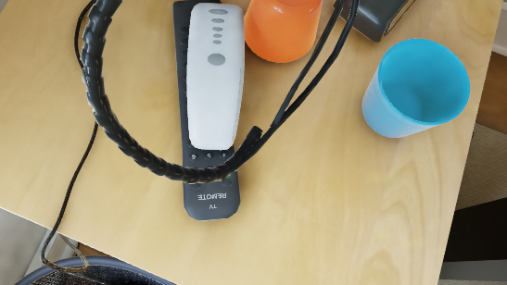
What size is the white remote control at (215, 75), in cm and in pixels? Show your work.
Real size ≈ 13.4 cm
Edge pixels: (215, 3), (215, 149)
Size in pixels = 149 - 3 = 146 px
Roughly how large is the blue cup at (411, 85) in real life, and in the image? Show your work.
Real size ≈ 9.2 cm
Edge pixels: (362, 102), (465, 68)
Size in pixels = sqrt((465 - 362)^2 + (102 - 68)^2) = 108 px
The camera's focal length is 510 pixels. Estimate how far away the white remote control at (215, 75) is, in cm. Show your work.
Distance = focal length * real size / size in pixels = 510 * 13.4 / 146 = 46.8 cm
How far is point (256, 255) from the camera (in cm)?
44.4
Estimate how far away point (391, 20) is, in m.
0.49
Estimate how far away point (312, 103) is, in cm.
49.6
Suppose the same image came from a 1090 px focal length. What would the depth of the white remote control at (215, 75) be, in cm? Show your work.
Distance = focal length * real size / size in pixels = 1090 * 13.4 / 146 = 100.0 cm
